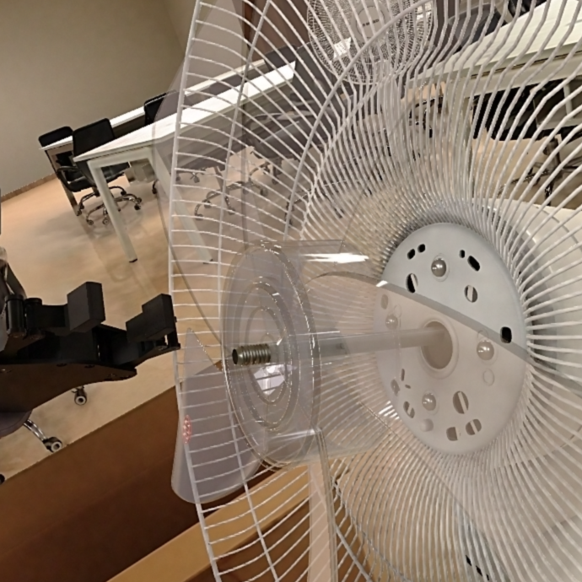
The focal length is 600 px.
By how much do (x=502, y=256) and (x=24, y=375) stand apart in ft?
0.79

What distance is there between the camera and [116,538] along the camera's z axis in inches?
39.66

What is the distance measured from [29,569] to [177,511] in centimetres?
24.6

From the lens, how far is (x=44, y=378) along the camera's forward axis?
32.2cm

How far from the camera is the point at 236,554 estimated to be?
0.88m

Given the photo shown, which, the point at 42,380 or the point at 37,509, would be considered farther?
the point at 37,509

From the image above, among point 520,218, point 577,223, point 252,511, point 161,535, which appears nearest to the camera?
point 520,218

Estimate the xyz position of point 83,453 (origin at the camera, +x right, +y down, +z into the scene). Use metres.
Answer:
(-0.338, 0.265, 0.975)

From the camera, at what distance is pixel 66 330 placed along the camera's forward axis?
0.28m

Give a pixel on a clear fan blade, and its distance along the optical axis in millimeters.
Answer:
[352,355], 197 millimeters

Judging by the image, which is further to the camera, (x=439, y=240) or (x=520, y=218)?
(x=439, y=240)

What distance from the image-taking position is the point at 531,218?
19.7 centimetres

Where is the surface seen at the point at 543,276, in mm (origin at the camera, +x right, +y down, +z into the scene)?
(94, -5, 222)

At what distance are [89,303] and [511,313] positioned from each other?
17.8cm

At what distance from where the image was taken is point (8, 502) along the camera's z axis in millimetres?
935

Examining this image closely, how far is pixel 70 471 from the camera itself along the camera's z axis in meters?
0.97

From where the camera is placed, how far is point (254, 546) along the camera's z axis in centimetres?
88.9

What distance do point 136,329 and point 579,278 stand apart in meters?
0.21
